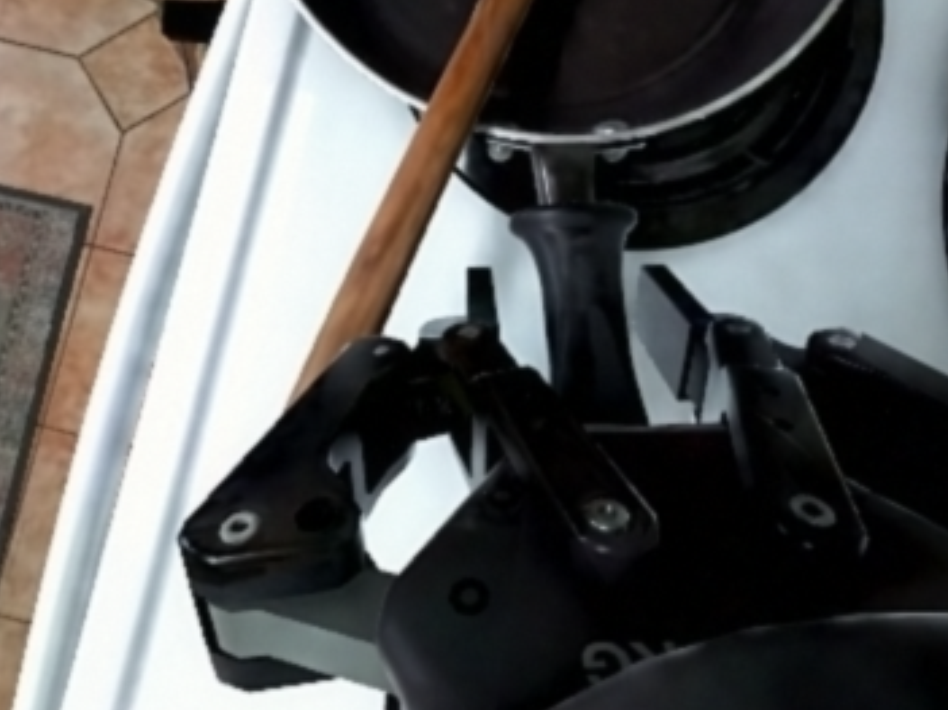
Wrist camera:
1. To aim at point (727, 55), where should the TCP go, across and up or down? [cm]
Roughly 6.3 cm right and 6.4 cm up.
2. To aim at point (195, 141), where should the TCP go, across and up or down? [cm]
Roughly 16.1 cm left and 1.9 cm up.
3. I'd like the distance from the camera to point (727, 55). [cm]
About 20.1 cm.
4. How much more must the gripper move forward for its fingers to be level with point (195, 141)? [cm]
Looks like 14.2 cm.
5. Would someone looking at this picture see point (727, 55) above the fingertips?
Yes.
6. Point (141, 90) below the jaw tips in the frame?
No.
